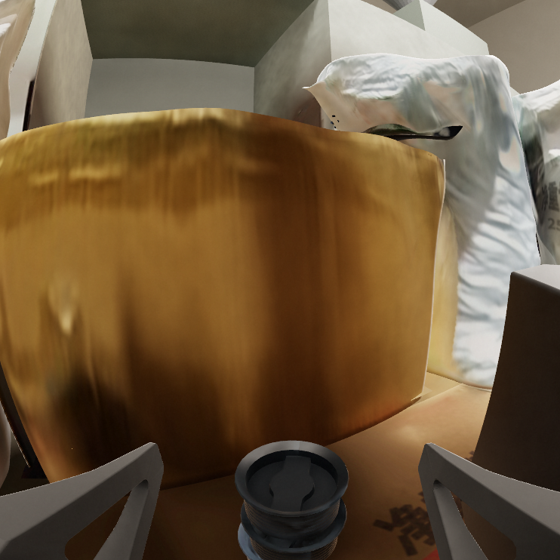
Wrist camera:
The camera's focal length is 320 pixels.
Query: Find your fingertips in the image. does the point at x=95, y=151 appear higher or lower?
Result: higher
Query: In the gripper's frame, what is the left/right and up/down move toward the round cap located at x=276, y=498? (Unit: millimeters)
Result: left: 10, then down: 90
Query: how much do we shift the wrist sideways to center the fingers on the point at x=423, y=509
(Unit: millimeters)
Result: right: 131
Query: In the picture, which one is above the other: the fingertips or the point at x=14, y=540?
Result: the fingertips
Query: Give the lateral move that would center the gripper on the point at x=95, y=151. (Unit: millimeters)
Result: left: 156
